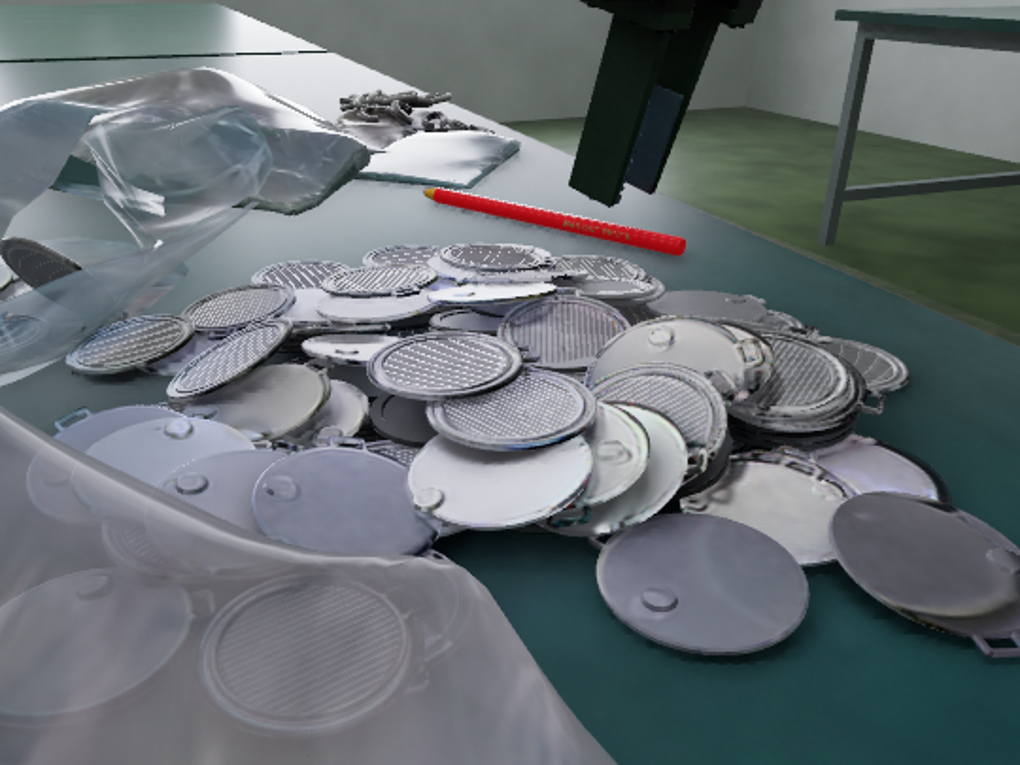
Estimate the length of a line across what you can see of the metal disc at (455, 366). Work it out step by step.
Actual size ≈ 4.1 cm
Opposite edges: (366, 366), (523, 366)
Apparent size = 523 - 366 = 157 px
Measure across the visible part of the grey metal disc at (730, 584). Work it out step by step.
Actual size ≈ 4.2 cm
Opposite edges: (596, 584), (807, 584)
Apparent size = 807 - 596 = 211 px
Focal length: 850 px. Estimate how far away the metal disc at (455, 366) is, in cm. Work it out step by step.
Depth = focal length · actual size / apparent size = 850 · 4.1 / 157 = 22.2 cm
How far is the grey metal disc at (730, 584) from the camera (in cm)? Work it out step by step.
Depth = focal length · actual size / apparent size = 850 · 4.2 / 211 = 16.9 cm
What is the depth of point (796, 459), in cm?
21.3
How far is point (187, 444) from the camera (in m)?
0.21
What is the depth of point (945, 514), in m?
0.19
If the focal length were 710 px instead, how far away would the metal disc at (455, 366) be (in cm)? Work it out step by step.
Depth = focal length · actual size / apparent size = 710 · 4.1 / 157 = 18.5 cm
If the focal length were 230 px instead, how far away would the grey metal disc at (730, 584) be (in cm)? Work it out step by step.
Depth = focal length · actual size / apparent size = 230 · 4.2 / 211 = 4.6 cm
